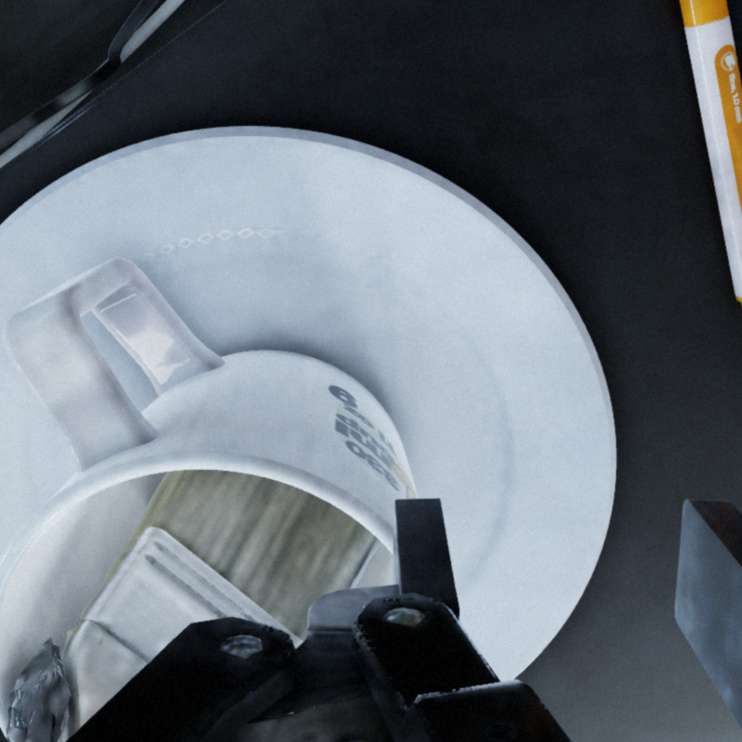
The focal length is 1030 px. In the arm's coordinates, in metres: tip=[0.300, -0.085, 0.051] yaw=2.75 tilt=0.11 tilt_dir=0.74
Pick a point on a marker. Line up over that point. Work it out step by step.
Marker: at (703, 39)
Where the gripper would land: (501, 335)
Offset right in the image ≈ 0.044 m
Offset up in the image ≈ 0.075 m
Image right, in the arm's axes = (cos(yaw), sin(yaw)) = (cos(2.75), sin(2.75)) = (-0.924, 0.382)
Image up, in the arm's axes = (-sin(yaw), cos(yaw)) = (-0.382, -0.924)
Move = offset right * image right + offset up * image up = 0.044 * (-0.924, 0.382) + 0.075 * (-0.382, -0.924) = (-0.069, -0.052) m
Target = tip + move = (0.300, -0.085) + (-0.069, -0.052) = (0.231, -0.137) m
Length of the move = sqrt((-0.069)^2 + (-0.052)^2) = 0.086 m
Lined up to begin with (within 0.02 m)? 0.086 >= 0.02, so no
